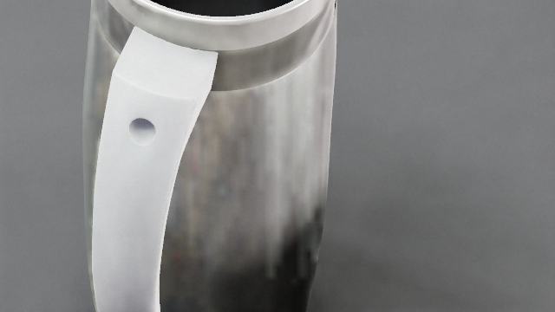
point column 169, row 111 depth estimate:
0.46 meters
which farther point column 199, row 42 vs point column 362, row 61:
Point column 362, row 61
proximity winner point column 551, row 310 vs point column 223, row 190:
Point column 223, row 190
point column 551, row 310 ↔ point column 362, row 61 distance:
0.15 meters
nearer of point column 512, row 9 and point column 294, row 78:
Point column 294, row 78
